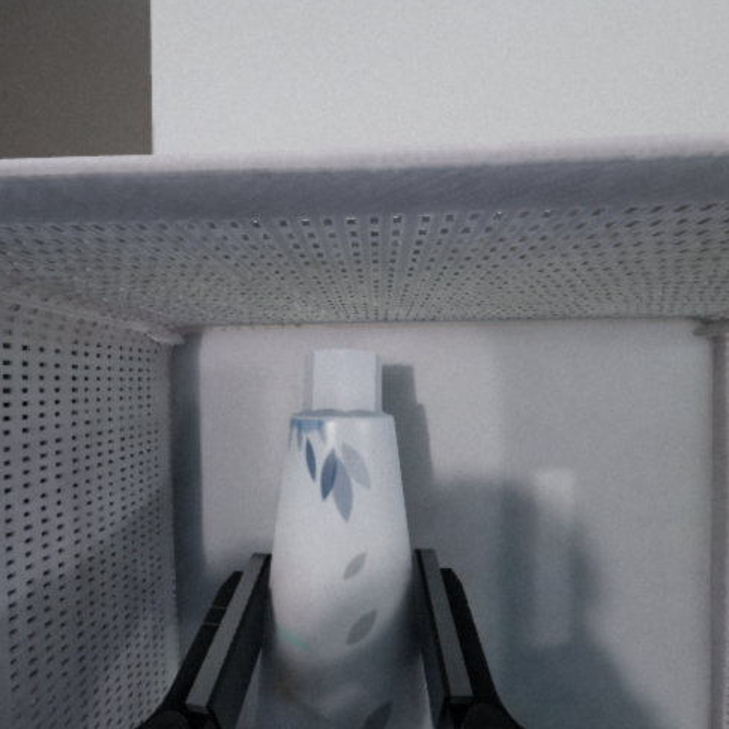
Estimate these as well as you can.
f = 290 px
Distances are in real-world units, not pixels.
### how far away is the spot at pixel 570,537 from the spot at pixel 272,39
Looks like 345mm.

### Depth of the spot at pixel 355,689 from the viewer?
79mm from the camera.

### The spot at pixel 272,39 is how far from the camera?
Around 174mm.

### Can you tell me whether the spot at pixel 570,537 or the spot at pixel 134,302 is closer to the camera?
Should be the spot at pixel 134,302.

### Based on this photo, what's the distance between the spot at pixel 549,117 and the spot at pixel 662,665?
My estimate is 323mm.

